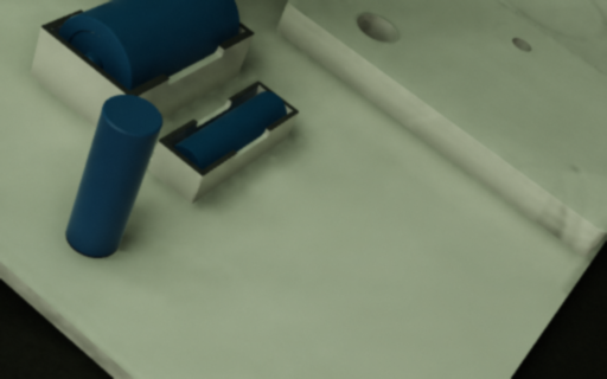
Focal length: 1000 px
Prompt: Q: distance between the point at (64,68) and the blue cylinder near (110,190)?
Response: 70 mm

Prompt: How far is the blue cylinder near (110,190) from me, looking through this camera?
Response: 266 mm

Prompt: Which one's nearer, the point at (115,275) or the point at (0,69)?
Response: the point at (115,275)

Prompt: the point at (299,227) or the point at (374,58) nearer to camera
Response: the point at (299,227)

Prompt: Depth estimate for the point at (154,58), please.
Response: 319 mm

